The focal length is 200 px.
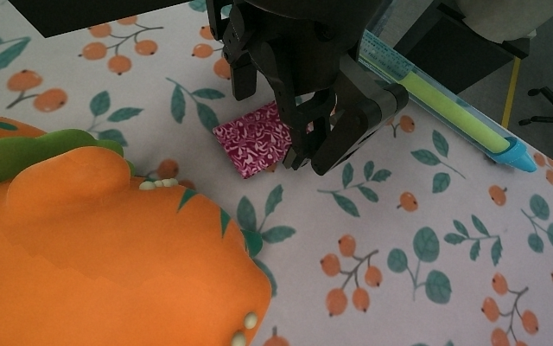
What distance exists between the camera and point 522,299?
0.208 m

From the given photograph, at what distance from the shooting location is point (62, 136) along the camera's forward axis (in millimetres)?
95

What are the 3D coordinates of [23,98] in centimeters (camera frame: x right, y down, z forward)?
(-21.8, -6.4, 17.2)

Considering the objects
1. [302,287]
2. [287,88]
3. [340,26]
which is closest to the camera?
[340,26]

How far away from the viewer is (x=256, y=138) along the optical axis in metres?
0.193

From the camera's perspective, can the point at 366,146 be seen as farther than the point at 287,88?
Yes

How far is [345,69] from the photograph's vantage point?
81 mm

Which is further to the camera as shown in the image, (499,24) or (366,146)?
(499,24)

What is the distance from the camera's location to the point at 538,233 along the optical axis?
0.236m

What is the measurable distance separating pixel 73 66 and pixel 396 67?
0.333m

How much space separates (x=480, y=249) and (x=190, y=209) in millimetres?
296

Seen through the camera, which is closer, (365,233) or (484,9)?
(365,233)

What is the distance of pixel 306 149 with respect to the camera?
12.7 centimetres

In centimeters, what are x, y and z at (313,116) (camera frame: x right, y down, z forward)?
(2.2, -3.3, 11.7)

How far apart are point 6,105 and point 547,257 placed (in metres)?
0.564

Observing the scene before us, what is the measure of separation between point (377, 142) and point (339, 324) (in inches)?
7.31

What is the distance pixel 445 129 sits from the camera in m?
0.255

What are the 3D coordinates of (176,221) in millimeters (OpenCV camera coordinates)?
(-43, 21, 85)

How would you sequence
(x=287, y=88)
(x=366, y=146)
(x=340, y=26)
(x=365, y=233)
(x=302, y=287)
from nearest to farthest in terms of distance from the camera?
(x=340, y=26)
(x=287, y=88)
(x=302, y=287)
(x=365, y=233)
(x=366, y=146)

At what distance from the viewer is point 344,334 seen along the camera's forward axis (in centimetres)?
16.7

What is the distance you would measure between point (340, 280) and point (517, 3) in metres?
0.461

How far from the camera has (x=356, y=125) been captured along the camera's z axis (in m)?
0.076

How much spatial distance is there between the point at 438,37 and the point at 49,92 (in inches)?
21.58
